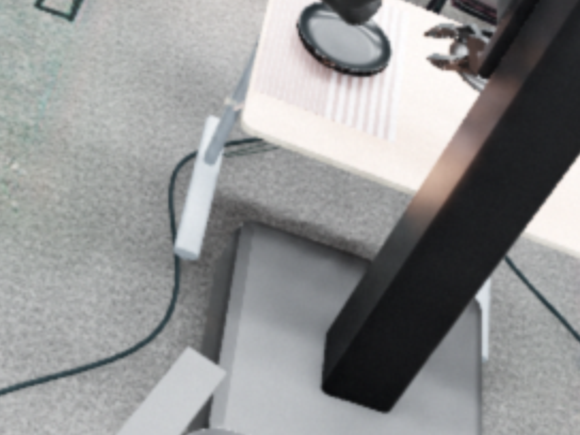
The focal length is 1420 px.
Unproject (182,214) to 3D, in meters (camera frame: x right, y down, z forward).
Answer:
(-0.247, -0.007, 3.260)

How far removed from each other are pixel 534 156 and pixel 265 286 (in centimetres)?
78.1

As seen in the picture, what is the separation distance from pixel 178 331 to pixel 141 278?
154 mm

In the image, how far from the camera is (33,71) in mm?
3434

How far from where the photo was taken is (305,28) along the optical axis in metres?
2.931

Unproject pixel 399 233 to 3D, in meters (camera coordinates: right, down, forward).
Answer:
(0.199, 0.029, 2.572)

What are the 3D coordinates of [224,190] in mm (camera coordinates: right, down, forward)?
(-156, -64, 3405)

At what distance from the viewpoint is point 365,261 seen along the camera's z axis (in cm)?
303.6

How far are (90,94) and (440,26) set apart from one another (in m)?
1.024

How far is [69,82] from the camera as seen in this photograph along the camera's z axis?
3.457 m

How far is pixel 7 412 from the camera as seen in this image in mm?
2765

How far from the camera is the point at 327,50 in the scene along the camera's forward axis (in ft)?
9.568

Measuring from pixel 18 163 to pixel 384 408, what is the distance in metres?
1.046

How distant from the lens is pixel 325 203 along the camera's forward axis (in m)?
3.506

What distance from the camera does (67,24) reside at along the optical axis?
11.795 ft

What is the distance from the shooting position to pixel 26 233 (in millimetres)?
3087
